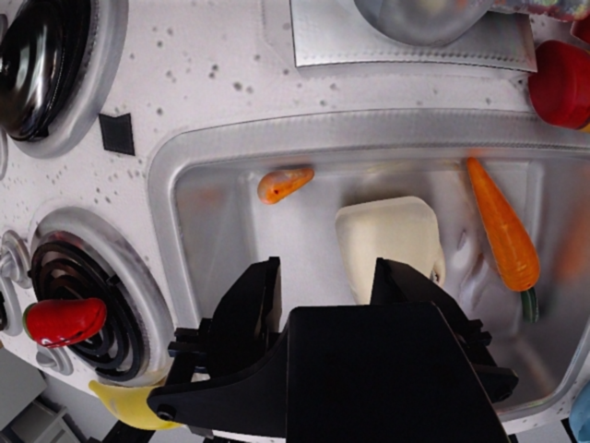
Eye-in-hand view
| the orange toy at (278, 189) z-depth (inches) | 6.9 |
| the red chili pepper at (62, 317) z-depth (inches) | 4.9 |
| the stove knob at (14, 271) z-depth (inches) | 6.8 |
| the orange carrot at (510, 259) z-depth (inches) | 6.0 |
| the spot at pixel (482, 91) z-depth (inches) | 3.9 |
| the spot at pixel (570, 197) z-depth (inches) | 5.2 |
